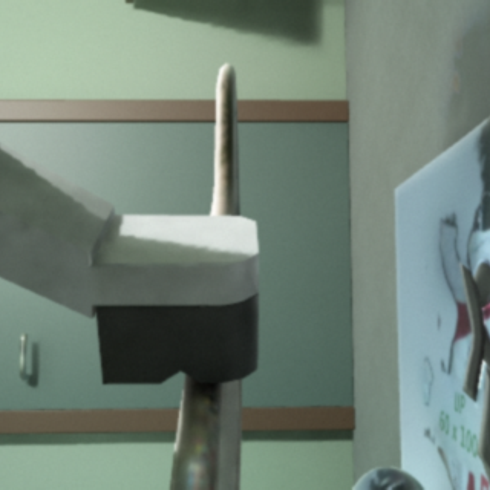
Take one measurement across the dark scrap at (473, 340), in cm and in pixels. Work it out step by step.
Actual size: about 17.3 cm
Endpoints: (471, 275), (475, 402)
Apparent size = sqrt((475 - 471)^2 + (402 - 275)^2) = 127 px
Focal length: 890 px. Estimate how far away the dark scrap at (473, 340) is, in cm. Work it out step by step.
Distance = focal length * actual size / apparent size = 890 * 17.3 / 127 = 121.2 cm
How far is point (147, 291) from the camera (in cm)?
9.6
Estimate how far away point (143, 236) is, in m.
0.103
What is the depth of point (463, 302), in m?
1.287
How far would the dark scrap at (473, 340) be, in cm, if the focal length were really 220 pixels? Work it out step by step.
Distance = focal length * actual size / apparent size = 220 * 17.3 / 127 = 30.0 cm
